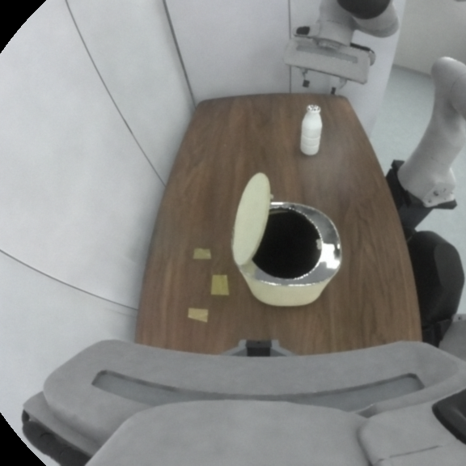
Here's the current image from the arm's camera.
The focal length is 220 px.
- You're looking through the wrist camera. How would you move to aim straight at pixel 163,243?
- Move 22.3 cm to the left and 9.5 cm up.
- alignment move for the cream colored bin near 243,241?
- Just 1.7 cm to the left and 8.7 cm up.
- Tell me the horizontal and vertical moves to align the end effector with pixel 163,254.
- Move the gripper 22.0 cm to the left and 6.9 cm up.
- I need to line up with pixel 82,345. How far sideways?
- Looks like 36.7 cm to the left.
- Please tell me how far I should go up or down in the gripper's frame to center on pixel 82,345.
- Pixel 82,345 is 12.8 cm down.
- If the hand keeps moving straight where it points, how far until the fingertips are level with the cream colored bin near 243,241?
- 6.2 cm along the approach axis.
